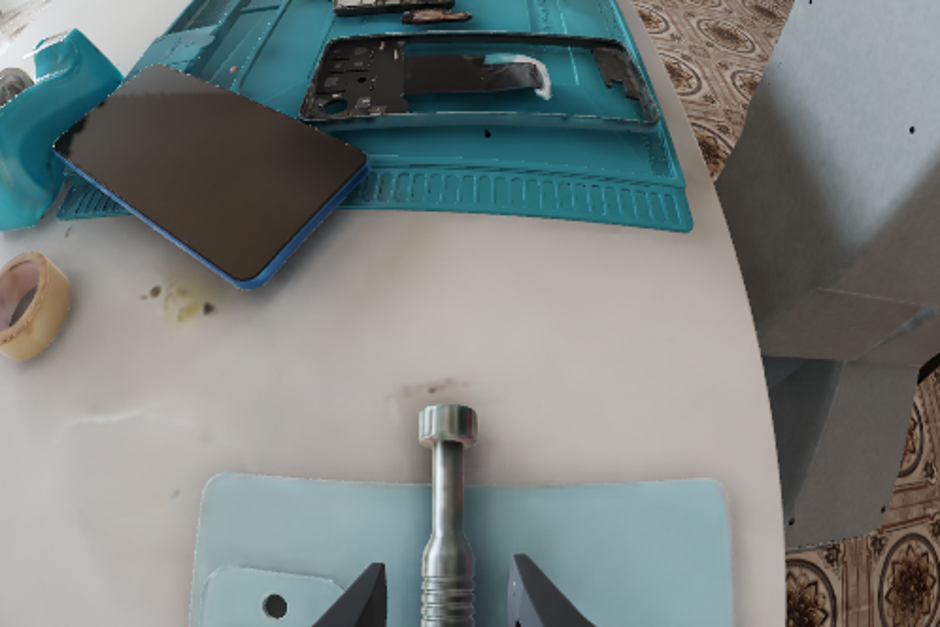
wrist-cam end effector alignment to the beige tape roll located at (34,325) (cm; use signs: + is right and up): (-16.7, 4.0)
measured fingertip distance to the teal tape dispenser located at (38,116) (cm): 28.2
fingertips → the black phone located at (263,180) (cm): 15.7
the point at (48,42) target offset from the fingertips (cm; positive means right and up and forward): (-23.7, 19.1, 15.5)
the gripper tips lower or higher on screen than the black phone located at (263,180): lower
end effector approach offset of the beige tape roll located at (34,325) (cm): 6.6
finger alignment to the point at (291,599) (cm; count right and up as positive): (-4.4, -2.7)
